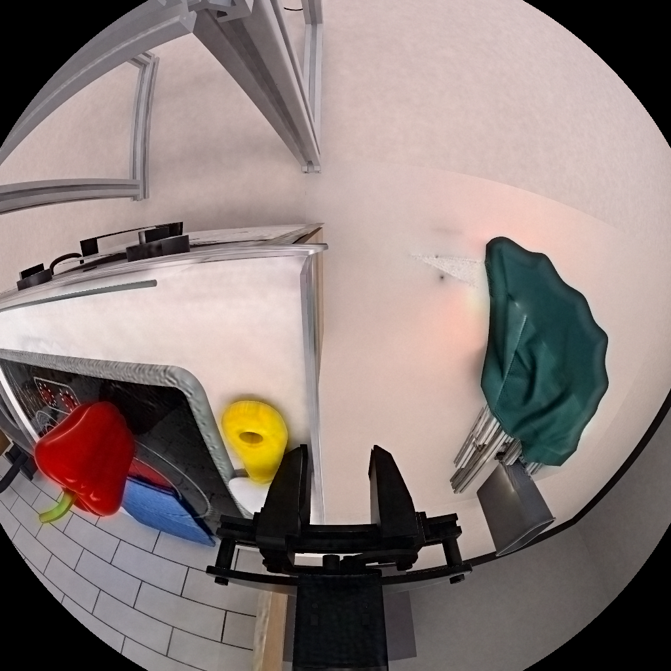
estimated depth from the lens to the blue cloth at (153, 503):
14.8 centimeters
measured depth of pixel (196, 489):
13.6 centimeters
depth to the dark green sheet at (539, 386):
60.8 centimeters
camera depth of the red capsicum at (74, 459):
6.2 centimeters
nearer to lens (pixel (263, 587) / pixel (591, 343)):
pixel (263, 587)
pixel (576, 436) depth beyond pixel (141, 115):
53.1 centimeters
